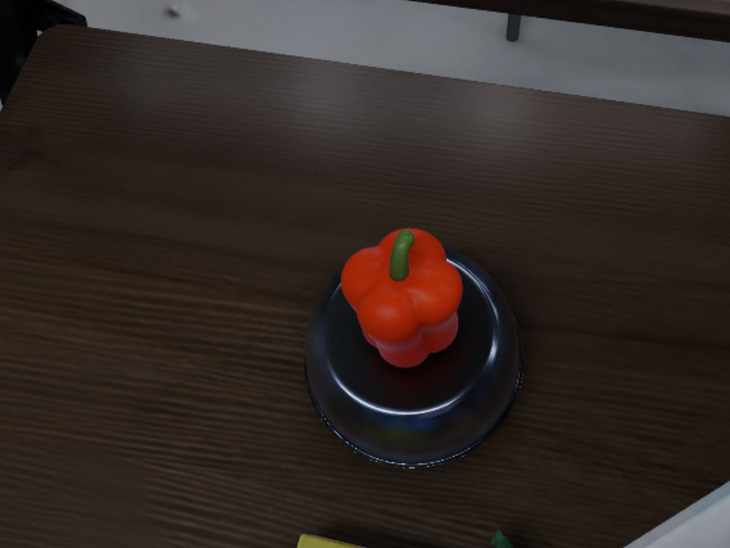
Prompt: Tell me the distance from the viewpoint to the orange red bell pepper.
A: 0.260 m B: 0.169 m
Response: A

Prompt: Planning a pinch grasp: is the orange red bell pepper narrower than the 0.02 m finger gap?
A: Yes B: No
Response: B

